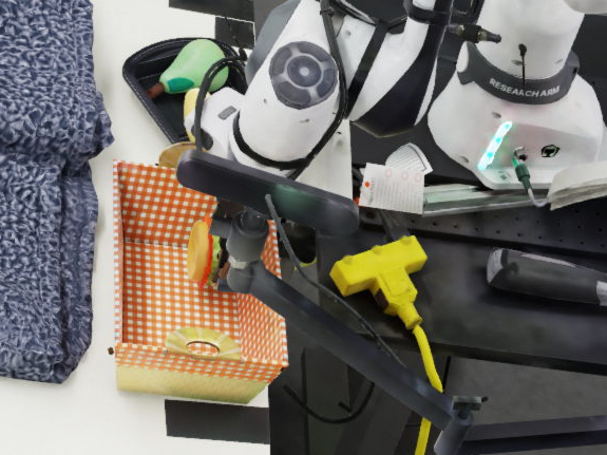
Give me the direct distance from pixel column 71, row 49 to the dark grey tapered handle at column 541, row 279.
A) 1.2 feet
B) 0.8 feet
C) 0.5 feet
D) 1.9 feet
D
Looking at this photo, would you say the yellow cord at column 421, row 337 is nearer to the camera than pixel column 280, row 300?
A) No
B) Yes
A
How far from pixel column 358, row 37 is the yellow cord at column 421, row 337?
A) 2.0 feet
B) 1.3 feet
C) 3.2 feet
B
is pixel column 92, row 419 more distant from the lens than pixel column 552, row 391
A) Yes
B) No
B
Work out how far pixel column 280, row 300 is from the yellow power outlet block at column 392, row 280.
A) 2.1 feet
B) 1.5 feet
B
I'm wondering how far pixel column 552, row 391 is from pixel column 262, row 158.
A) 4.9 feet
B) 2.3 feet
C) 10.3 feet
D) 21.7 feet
A
